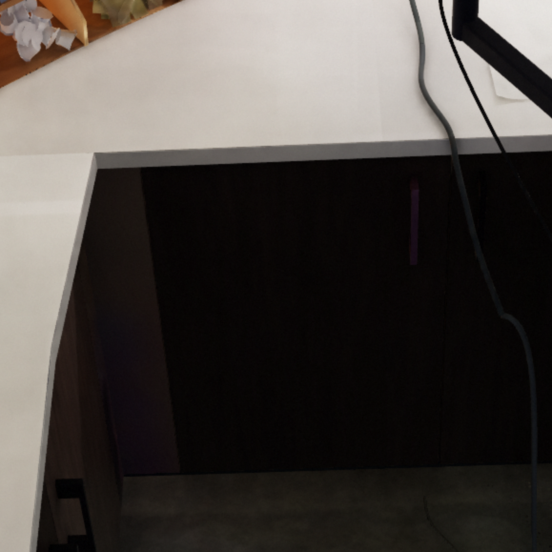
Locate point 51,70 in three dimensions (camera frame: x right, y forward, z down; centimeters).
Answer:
(-32.8, 258.6, -30.0)

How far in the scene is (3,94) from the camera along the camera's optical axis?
2552 mm

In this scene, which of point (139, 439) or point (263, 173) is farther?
point (139, 439)

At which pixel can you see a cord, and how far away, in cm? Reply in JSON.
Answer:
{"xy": [439, 112], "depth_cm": 246.6}

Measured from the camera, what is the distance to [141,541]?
10.003ft

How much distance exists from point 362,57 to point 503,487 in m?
0.90

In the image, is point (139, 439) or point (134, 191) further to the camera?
point (139, 439)

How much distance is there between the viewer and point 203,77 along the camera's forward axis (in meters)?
2.56

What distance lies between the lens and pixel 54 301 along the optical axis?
2267 millimetres

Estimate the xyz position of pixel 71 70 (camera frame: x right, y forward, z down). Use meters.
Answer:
(-0.297, 2.584, -0.300)

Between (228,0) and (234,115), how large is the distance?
265 mm

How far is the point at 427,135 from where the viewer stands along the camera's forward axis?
2.46 meters

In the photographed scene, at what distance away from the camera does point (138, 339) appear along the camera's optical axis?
276.7 cm

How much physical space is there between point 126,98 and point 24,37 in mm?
182

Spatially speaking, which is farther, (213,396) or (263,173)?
(213,396)

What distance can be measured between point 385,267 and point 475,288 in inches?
5.75

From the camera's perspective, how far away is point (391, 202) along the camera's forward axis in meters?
2.56

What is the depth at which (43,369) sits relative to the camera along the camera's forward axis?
2188 mm
